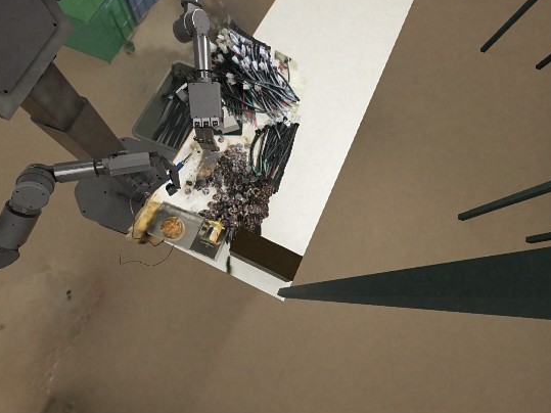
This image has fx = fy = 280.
Q: The black cables near (272, 146) is it farther from camera than the grey metal box near (203, 239)?
A: yes
Q: The green crate near (103, 26) is it farther from camera than the spot at (391, 303)?
A: yes
Q: The dark brown box near (260, 253) is it farther from camera than the spot at (158, 136)?
A: no
Q: The spot at (462, 292) is it farther from camera than the spot at (200, 93)?
A: no
Q: The spot at (249, 44) is it farther from camera than the spot at (463, 300)?
A: yes
Q: Need depth of the spot at (56, 71) from the camera.
A: The spot at (56, 71) sits about 74.7 cm away.
